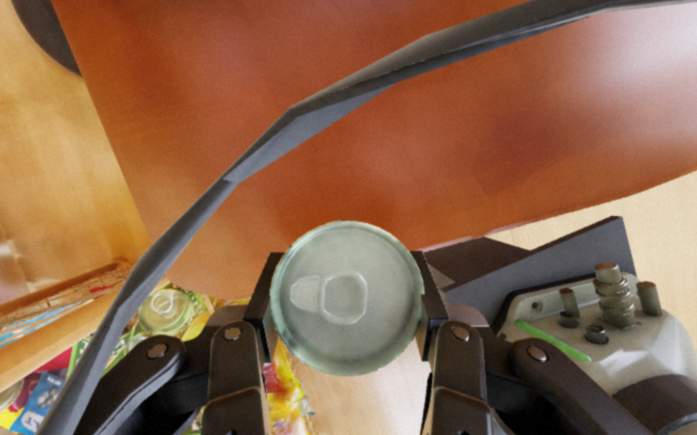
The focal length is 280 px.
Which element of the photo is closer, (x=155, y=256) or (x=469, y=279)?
(x=155, y=256)

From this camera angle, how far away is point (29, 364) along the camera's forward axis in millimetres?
143

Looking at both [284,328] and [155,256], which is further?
[284,328]

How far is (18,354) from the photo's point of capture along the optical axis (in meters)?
0.14

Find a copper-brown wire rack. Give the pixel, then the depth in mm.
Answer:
(28, 353), 144 mm

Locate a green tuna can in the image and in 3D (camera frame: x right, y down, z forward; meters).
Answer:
(354, 304), at (0.002, 0.031, 0.101)

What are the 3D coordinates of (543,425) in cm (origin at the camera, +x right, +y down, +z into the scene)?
(5.5, 5.8, 8.1)

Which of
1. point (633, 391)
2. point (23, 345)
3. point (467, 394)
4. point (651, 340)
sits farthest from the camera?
point (651, 340)

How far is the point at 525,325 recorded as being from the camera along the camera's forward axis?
1.012ft

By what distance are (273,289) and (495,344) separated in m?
0.07

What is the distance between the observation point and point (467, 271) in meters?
0.46

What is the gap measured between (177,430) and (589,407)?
4.07 inches

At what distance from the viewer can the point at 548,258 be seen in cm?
33.9

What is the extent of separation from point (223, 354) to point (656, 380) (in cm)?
32.7

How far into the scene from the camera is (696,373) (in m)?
0.25

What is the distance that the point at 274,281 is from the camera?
0.315 ft

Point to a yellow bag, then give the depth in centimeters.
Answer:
(297, 390), 59.7 centimeters

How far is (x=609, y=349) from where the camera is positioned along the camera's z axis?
25.6 centimetres

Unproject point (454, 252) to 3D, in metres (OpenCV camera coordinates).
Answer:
(0.203, 0.066, 0.548)
